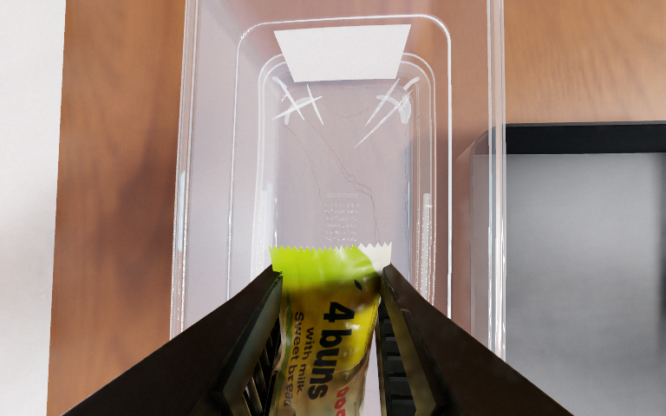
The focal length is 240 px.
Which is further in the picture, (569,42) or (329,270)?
(569,42)

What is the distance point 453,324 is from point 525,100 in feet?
0.734

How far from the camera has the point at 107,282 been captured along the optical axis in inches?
8.62

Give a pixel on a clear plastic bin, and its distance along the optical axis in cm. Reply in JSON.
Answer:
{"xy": [386, 155], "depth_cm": 19.1}

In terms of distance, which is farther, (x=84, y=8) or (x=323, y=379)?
(x=84, y=8)

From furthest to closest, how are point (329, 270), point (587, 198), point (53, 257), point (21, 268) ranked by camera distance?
point (53, 257), point (21, 268), point (587, 198), point (329, 270)

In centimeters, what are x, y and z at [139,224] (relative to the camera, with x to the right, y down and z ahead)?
(-18.0, 1.5, 21.9)

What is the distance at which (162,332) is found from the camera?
212mm

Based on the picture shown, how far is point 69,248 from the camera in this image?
0.224 m

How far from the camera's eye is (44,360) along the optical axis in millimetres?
218

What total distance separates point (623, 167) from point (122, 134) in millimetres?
427

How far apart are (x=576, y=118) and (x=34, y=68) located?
468mm

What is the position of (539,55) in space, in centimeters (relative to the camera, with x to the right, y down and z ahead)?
(17.0, -12.6, 19.4)

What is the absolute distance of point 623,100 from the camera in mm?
187

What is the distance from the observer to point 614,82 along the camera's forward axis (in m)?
0.188

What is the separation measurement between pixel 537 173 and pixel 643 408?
18.7cm

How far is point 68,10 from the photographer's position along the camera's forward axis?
0.772 feet

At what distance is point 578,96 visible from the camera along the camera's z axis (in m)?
0.190
